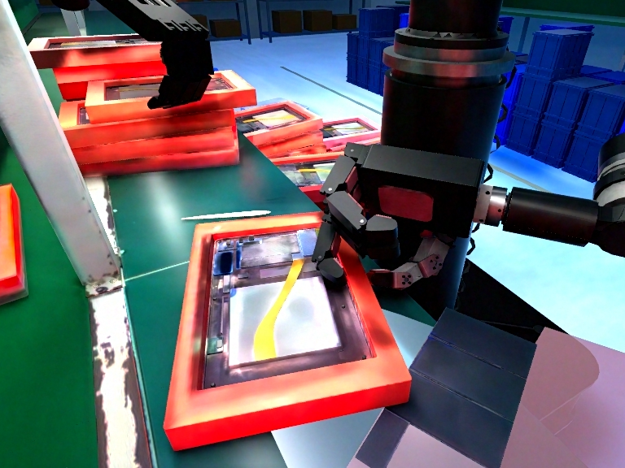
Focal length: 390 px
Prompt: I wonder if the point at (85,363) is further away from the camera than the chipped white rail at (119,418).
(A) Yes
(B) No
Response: (A) Yes

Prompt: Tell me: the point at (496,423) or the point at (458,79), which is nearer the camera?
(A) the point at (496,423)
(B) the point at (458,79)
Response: (A) the point at (496,423)

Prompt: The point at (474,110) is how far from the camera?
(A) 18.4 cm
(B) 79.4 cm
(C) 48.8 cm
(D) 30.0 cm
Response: (C) 48.8 cm

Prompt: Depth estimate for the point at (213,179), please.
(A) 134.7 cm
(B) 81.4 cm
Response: (B) 81.4 cm

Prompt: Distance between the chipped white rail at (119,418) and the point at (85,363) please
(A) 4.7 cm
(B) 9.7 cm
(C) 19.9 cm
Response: (B) 9.7 cm

